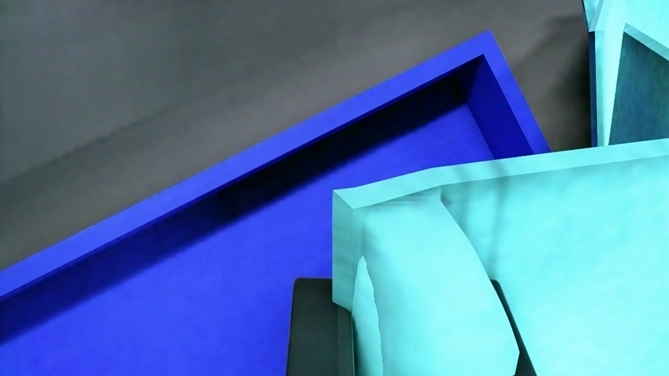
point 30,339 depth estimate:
24.9 centimeters
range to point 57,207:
25.9 centimeters
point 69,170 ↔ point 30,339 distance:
7.1 centimeters
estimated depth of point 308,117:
28.3 centimeters
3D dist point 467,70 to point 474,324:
23.6 centimeters
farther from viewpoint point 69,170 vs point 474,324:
Point 69,170
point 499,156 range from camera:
29.0 centimeters
